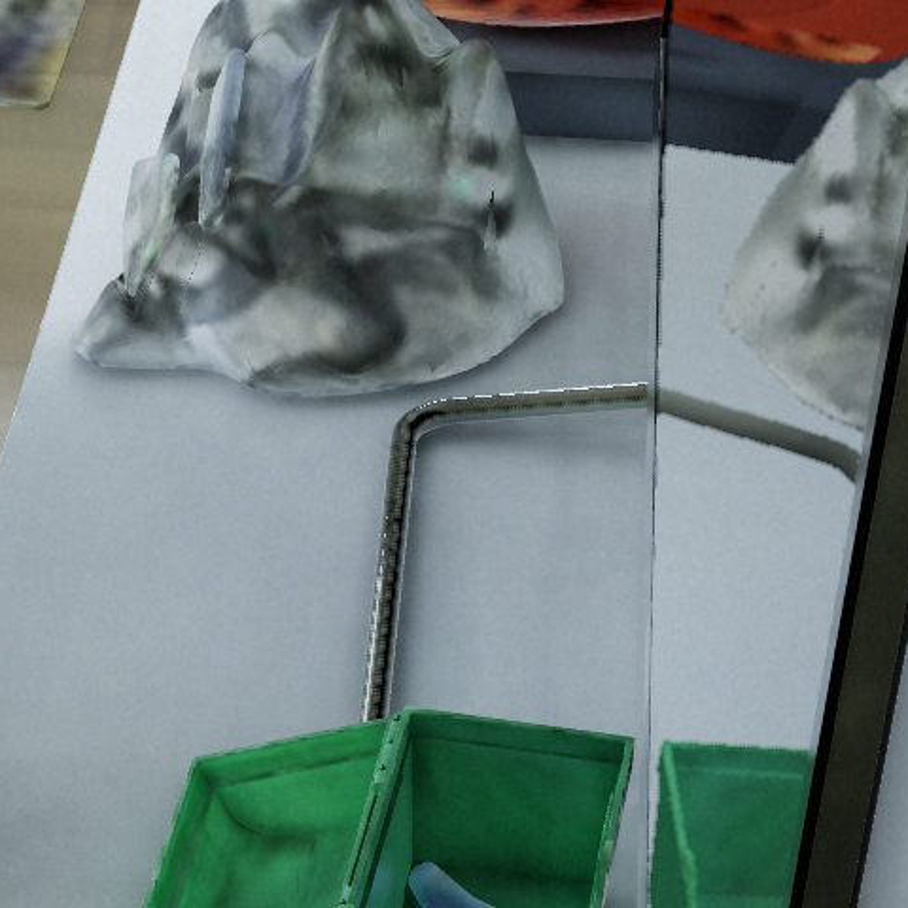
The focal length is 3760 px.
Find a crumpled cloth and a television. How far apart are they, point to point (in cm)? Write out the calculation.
Crumpled cloth: pixel (339, 131), depth: about 154.2 cm
Television: pixel (837, 394), depth: about 77.2 cm
Offset across the image: about 19.0 cm
Depth offset = 154.2 - 77.2 = 77.0 cm
Straight-line distance = sqrt(offset across the image^2 + depth offset^2) = sqrt(19.0^2 + 77.0^2) = 79.3 cm
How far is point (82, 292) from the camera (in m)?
1.614
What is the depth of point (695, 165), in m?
1.351
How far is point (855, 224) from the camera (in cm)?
77.0
